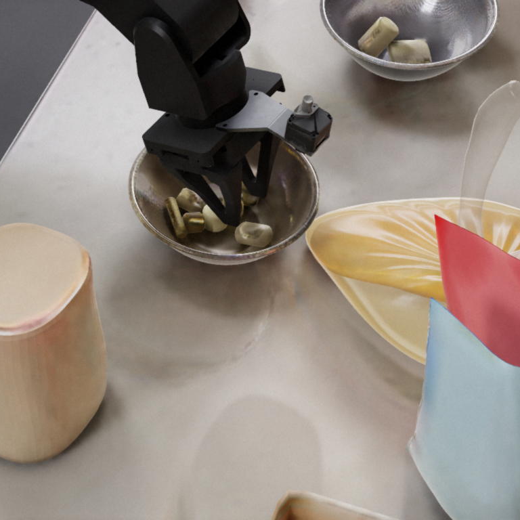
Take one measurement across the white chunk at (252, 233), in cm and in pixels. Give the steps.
Real size ~ 3.0 cm
Edges: (234, 231), (272, 237)
Apparent size = sqrt((272 - 234)**2 + (237 - 231)**2) = 38 px
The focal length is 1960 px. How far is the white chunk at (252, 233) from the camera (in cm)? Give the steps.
Distance = focal length * real size / apparent size = 1960 * 3.0 / 38 = 154.7 cm
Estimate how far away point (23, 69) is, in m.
2.382
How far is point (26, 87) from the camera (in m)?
2.362
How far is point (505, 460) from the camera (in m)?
1.257
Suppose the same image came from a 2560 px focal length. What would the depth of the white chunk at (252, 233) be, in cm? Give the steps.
Distance = focal length * real size / apparent size = 2560 * 3.0 / 38 = 202.1 cm
